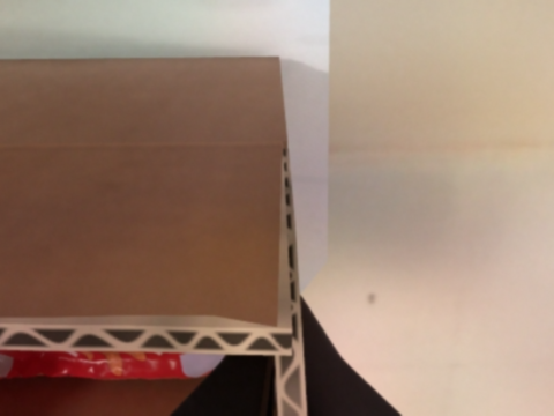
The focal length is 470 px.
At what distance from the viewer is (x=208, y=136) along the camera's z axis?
9.8 cm

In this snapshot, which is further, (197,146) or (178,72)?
(178,72)

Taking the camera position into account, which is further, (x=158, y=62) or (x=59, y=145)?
(x=158, y=62)

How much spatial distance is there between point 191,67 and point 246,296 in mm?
158

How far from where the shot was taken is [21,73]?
18.2cm

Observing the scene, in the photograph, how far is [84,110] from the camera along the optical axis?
0.122 metres

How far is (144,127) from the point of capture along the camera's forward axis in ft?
0.346

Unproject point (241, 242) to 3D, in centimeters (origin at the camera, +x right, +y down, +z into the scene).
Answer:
(-0.5, 0.4, 6.2)

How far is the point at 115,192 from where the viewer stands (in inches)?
2.93

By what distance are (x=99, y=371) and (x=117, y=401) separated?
0.014 metres

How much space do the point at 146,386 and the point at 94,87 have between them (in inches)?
4.23

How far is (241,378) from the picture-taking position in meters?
0.072

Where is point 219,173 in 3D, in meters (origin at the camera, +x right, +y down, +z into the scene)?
(-0.010, -0.006, 0.080)

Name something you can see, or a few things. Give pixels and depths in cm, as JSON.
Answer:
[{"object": "brown box", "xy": [166, 148], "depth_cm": 9.2}]

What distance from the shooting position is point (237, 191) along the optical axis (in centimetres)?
7.5

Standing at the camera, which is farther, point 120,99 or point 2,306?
point 120,99

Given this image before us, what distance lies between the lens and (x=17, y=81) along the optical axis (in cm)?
16.4

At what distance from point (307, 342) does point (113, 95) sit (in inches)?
3.80
